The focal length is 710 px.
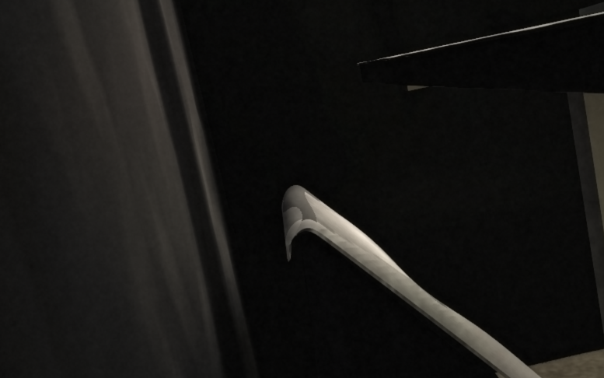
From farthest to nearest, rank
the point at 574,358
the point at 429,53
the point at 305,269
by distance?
the point at 574,358, the point at 305,269, the point at 429,53

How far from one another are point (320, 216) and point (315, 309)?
19.4 centimetres

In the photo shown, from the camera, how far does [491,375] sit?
121.4 cm

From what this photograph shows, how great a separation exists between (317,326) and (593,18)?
966mm

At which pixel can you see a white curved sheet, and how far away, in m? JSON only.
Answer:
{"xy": [305, 215], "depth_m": 1.213}

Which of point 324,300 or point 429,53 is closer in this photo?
point 429,53

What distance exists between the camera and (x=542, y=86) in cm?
28.7

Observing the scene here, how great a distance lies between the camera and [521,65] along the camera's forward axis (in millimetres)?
305

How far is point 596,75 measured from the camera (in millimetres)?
236

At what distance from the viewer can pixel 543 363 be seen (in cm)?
166.0

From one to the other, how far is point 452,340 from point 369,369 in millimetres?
168

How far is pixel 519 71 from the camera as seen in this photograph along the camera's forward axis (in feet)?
1.016

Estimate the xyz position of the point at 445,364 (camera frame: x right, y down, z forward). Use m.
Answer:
(0.236, 0.287, 1.164)

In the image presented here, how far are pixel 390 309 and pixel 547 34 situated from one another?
2.994ft

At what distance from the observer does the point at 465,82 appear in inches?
15.98

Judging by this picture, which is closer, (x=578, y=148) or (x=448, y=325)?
(x=578, y=148)

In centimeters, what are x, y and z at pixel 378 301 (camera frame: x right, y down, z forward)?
(12.4, 18.1, 114.3)

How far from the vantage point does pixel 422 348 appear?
3.798ft
